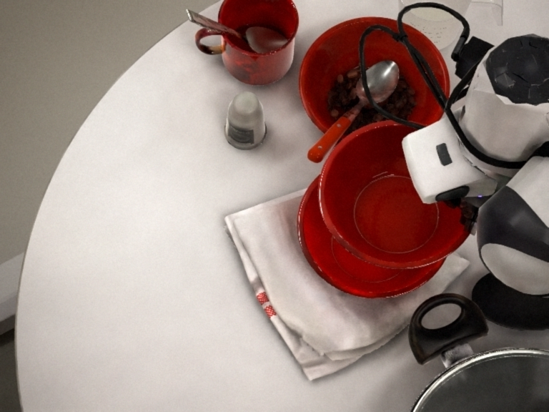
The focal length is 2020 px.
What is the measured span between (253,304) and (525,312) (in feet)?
0.935

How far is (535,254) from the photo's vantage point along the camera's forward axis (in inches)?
64.88

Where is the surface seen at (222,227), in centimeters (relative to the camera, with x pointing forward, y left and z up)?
(216.0, 5.5, -2.3)

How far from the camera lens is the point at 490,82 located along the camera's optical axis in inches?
66.08

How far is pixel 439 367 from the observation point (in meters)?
2.102

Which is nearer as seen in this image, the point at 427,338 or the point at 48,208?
the point at 427,338

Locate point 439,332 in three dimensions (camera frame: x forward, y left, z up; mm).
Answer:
(2002, -163, -125)

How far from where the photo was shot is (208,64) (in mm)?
2237

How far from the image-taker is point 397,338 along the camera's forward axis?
6.933 feet

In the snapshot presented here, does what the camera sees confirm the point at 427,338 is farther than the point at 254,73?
No

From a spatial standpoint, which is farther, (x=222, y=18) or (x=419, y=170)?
(x=222, y=18)

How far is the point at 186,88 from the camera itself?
7.300 feet

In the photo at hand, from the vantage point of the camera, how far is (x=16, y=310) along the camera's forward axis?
211.8 centimetres

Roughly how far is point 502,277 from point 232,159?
0.560 meters

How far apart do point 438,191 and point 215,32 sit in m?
0.472

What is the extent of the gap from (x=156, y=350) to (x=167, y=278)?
0.264 feet

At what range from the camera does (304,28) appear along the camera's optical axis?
225.7 centimetres
